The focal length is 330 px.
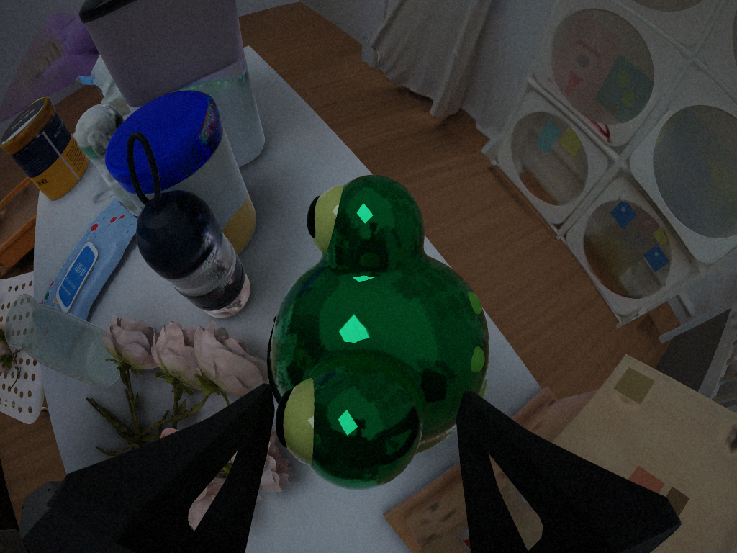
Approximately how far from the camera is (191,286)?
0.282 metres

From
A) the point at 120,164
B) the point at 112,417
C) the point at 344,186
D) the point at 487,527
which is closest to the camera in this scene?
the point at 487,527

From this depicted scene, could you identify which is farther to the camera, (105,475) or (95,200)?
(95,200)

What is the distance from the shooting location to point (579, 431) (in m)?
0.179

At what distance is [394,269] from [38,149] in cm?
67.3

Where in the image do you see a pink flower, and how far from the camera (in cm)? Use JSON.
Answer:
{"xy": [229, 365], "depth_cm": 27.1}

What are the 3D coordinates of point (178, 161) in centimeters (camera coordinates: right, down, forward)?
(-16.6, -10.0, 24.8)

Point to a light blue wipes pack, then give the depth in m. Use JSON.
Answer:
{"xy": [101, 232], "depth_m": 0.393}

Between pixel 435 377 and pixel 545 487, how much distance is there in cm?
6.0

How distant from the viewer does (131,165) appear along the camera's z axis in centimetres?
19.6

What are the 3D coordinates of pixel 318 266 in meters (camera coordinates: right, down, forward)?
(-0.020, -0.004, 0.132)

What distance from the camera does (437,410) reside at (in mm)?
112

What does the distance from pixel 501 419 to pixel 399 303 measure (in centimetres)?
5.0

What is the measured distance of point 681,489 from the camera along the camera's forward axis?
0.107 meters

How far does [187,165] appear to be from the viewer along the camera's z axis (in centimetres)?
25.9

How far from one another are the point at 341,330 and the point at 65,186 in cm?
69.7

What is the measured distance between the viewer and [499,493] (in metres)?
0.080

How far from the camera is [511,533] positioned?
70 millimetres

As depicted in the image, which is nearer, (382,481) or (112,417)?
(382,481)
